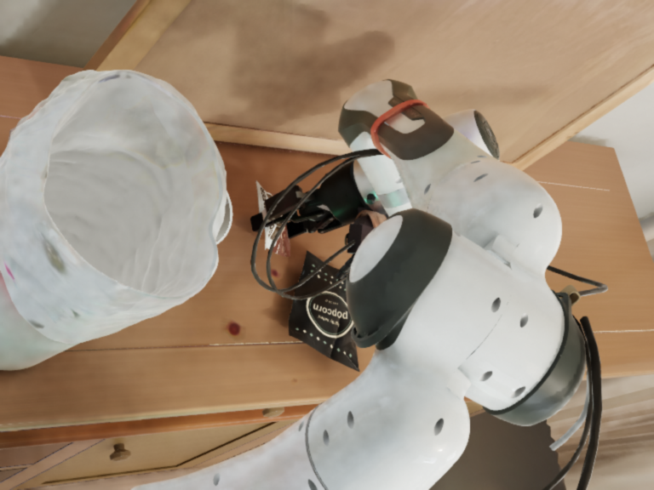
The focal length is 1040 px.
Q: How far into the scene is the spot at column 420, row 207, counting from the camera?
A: 3.3 feet
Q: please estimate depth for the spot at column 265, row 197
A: 4.7 feet
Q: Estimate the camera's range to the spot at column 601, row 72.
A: 5.4 feet
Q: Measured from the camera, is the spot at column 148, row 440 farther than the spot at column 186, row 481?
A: Yes
